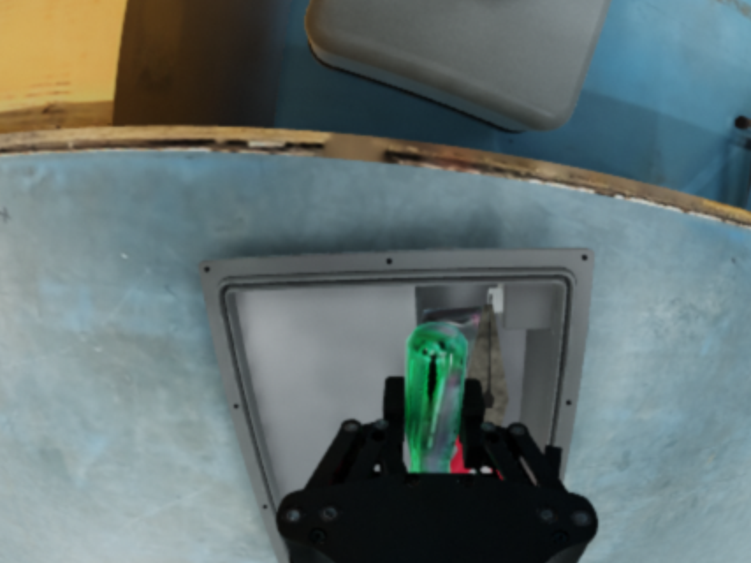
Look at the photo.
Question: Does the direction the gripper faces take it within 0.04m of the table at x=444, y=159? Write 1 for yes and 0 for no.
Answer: 0

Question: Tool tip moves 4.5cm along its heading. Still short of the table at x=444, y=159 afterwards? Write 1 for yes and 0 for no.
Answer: 1

